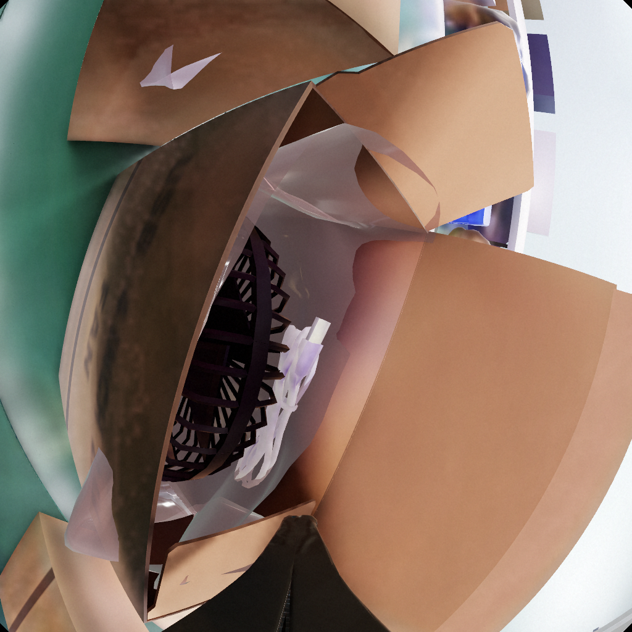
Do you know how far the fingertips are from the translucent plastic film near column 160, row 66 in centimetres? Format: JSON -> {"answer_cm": 17.0}
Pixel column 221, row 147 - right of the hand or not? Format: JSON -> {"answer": false}
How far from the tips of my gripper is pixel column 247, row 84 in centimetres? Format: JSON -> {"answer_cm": 17.4}
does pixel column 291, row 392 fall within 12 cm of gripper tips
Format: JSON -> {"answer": true}
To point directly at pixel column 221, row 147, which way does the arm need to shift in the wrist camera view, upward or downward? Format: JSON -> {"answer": "up"}
